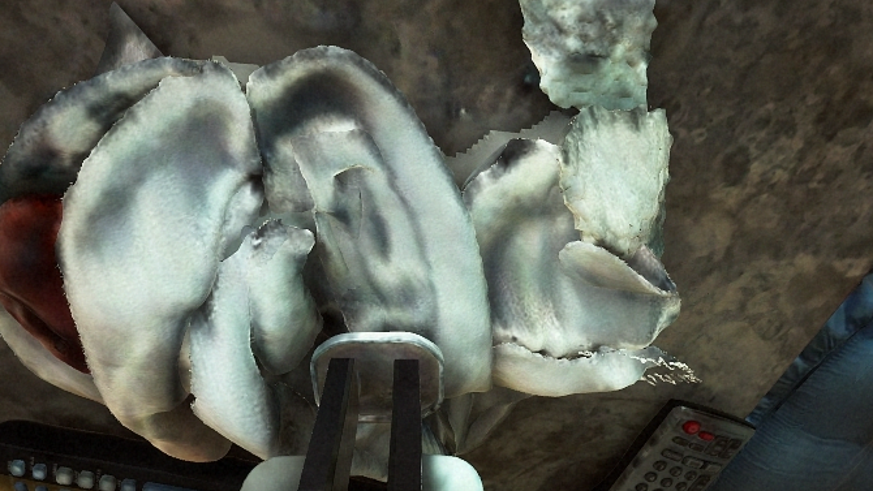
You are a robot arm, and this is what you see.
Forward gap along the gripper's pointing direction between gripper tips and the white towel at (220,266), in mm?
Close to 18 mm.
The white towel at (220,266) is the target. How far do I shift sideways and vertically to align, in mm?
Correction is 46 mm to the left and 28 mm up.
